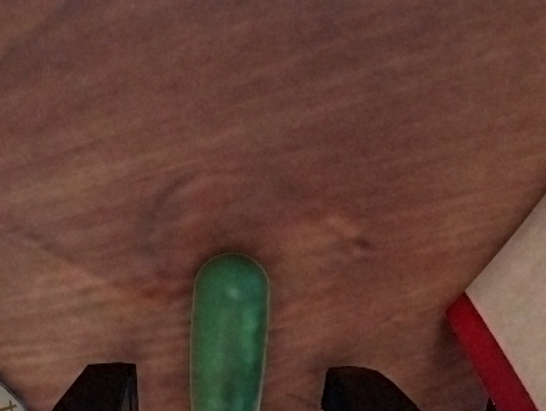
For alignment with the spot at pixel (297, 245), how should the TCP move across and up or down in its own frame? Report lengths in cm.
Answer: 1.6 centimetres right, then 3.4 centimetres up
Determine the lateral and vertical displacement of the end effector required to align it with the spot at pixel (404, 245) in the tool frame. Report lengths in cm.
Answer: 4.5 centimetres right, then 3.3 centimetres up
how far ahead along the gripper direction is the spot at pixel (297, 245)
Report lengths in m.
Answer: 0.012 metres
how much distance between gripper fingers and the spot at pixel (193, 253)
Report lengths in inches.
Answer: 1.4 inches
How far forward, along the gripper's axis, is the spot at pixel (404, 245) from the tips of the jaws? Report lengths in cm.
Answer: 1.2 centimetres
